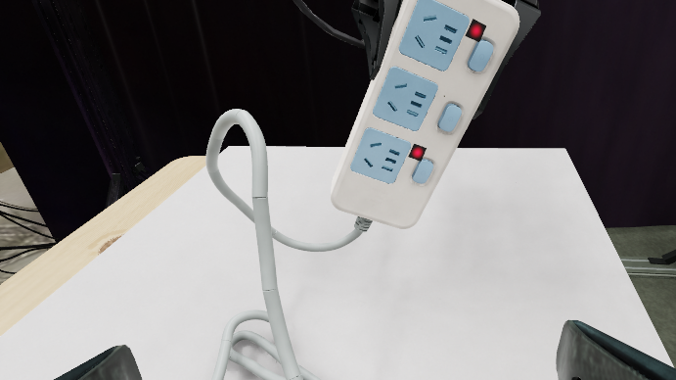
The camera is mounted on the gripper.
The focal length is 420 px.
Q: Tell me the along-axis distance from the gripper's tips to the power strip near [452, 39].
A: 203 millimeters
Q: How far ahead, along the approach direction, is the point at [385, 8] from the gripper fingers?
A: 220 millimeters
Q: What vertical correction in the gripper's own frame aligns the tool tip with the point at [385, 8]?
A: up: 69 millimeters
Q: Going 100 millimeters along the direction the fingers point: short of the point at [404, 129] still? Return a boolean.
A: true
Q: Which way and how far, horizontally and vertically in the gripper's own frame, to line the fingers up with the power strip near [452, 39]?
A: right: 65 millimeters; up: 52 millimeters
